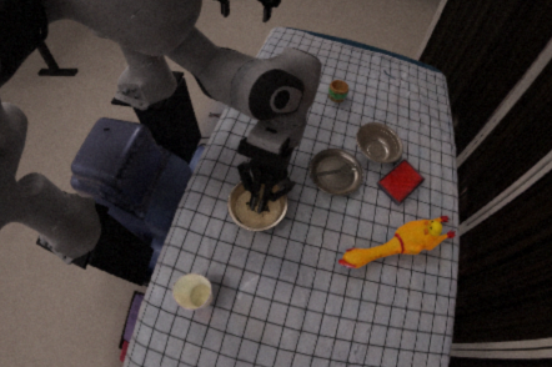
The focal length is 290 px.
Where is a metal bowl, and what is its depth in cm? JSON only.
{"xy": [284, 211], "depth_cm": 62.9}
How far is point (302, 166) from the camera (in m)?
0.733
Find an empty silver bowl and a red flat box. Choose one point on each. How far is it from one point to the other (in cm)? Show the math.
Empty silver bowl: at (384, 146), depth ≈ 78.4 cm
Red flat box: at (402, 180), depth ≈ 72.8 cm
Gap across the image ≈ 10.5 cm
Depth gap = 78.4 - 72.8 = 5.6 cm
Total distance = sqrt(gap across the image^2 + depth gap^2) = sqrt(10.5^2 + 5.6^2) = 11.9 cm
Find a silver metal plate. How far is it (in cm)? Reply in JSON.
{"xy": [336, 159], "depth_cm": 75.2}
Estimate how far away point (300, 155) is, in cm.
74.7
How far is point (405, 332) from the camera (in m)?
0.579
